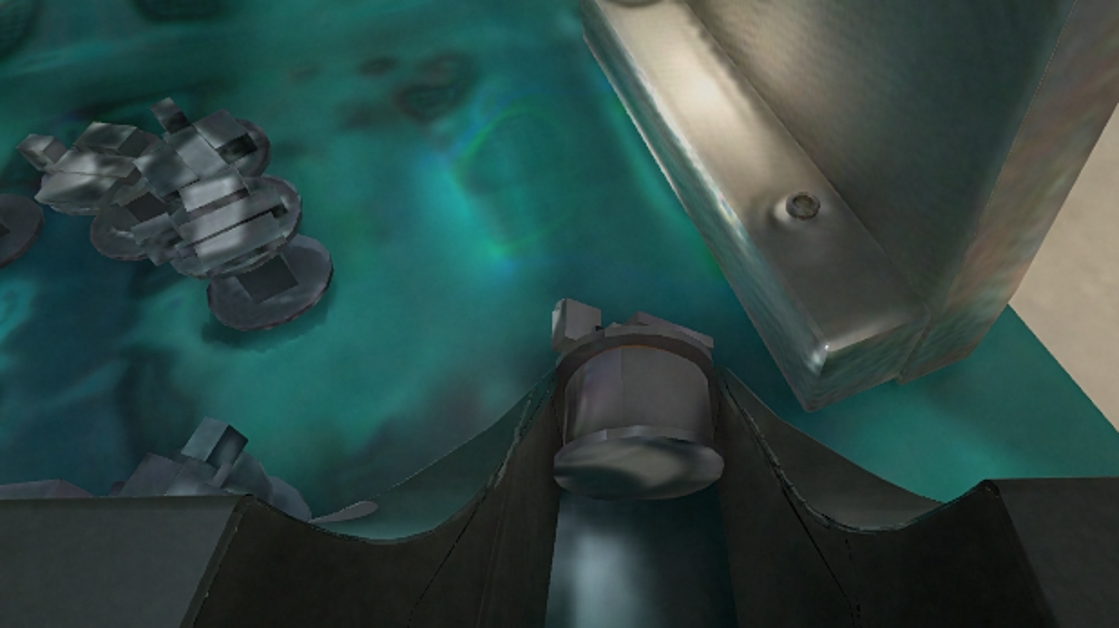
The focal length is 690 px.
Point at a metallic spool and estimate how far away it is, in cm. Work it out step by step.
Position in the image: (643, 453)
Edges: (565, 400), (709, 398)
Apparent span = sqrt((709 - 565)**2 + (400 - 398)**2) = 144 px
Real span ~ 2.8 cm
Distance = focal length * real span / apparent span = 690 * 2.8 / 144 = 13.4 cm
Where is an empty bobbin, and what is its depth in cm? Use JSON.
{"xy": [241, 268], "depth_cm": 15.1}
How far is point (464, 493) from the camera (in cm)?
8.3
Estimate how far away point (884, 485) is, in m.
0.082
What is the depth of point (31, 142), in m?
0.167
